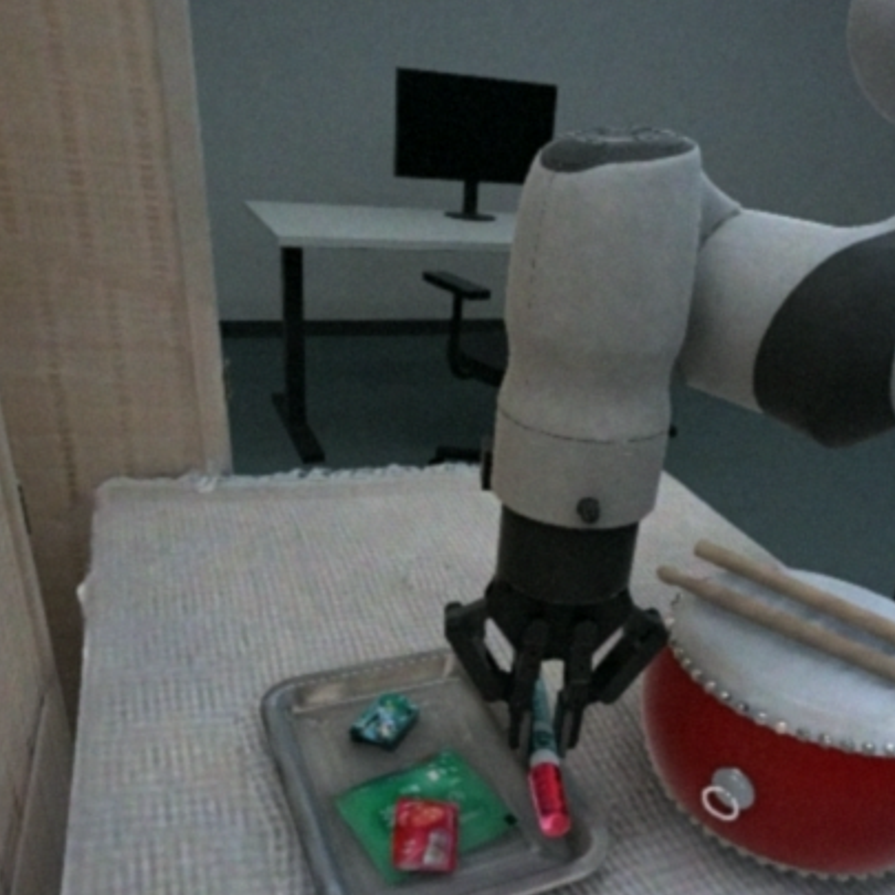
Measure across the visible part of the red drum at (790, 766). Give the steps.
Physical span ≈ 13.9 cm
Endpoints: (752, 854), (838, 660)
Span in pixels = √((838 - 752)² + (854 - 660)²) = 212 px
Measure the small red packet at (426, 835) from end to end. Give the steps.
Physical span ≈ 4.1 cm
Endpoints: (393, 833), (457, 837)
Span in pixels = √((457 - 393)² + (837 - 833)²) = 64 px
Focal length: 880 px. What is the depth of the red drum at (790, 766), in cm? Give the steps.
Depth = focal length · physical span / span in pixels = 880 · 13.9 / 212 = 57.7 cm
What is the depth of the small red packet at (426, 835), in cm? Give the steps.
Depth = focal length · physical span / span in pixels = 880 · 4.1 / 64 = 56.4 cm
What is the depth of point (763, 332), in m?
0.406
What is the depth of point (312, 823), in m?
0.564
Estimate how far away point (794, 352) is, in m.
0.393
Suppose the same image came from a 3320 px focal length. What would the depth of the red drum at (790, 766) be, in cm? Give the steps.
Depth = focal length · physical span / span in pixels = 3320 · 13.9 / 212 = 217.7 cm
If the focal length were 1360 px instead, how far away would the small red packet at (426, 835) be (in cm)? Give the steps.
Depth = focal length · physical span / span in pixels = 1360 · 4.1 / 64 = 87.1 cm
